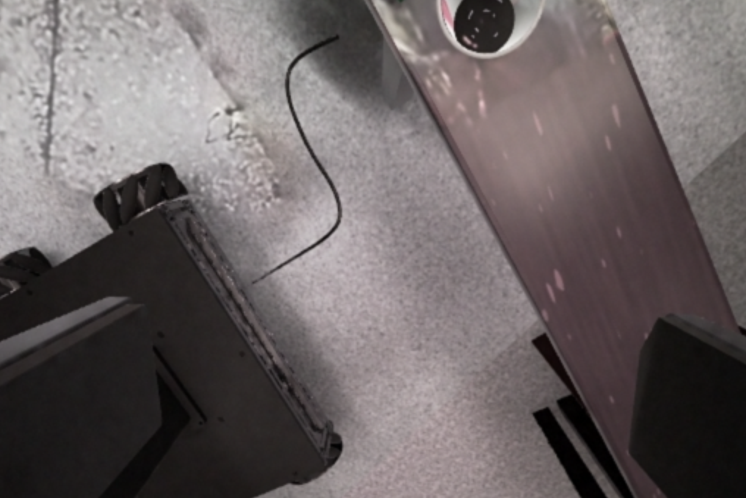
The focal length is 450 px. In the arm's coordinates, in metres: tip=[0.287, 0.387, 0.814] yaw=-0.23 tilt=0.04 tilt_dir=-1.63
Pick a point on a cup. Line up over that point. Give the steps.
Cup: pixel (485, 18)
Going straight down, the gripper lands at: (381, 168)
Gap right in the image ≈ 0.078 m
Gap up in the image ≈ 0.134 m
Image right, in the arm's axes = (cos(yaw), sin(yaw)) = (cos(-0.23), sin(-0.23)) = (0.974, -0.228)
Image up, in the arm's axes = (-sin(yaw), cos(yaw)) = (0.228, 0.974)
Move = gap right * image right + gap up * image up = 0.078 * (0.974, -0.228) + 0.134 * (0.228, 0.974) = (0.107, 0.113) m
Goal = tip + move = (0.287, 0.387) + (0.107, 0.113) = (0.394, 0.500) m
Distance to move = sqrt(0.107^2 + 0.113^2) = 0.156 m
Lined up before moving (within 0.02 m)? 0.156 >= 0.02, so no
